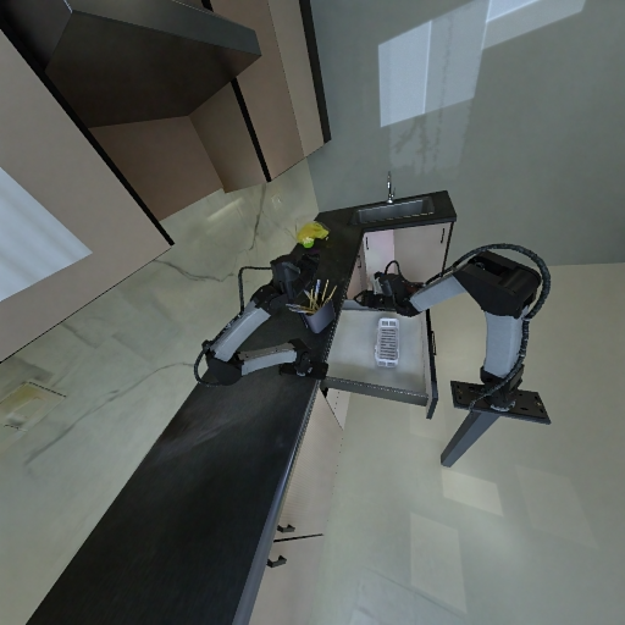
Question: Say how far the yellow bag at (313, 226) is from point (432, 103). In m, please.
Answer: 1.19 meters

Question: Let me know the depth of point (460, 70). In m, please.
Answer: 1.32 meters

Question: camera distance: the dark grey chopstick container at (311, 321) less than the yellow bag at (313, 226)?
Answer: yep

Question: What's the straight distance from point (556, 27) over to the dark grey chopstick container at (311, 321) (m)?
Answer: 2.13 meters

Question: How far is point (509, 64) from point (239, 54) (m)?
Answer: 1.76 meters

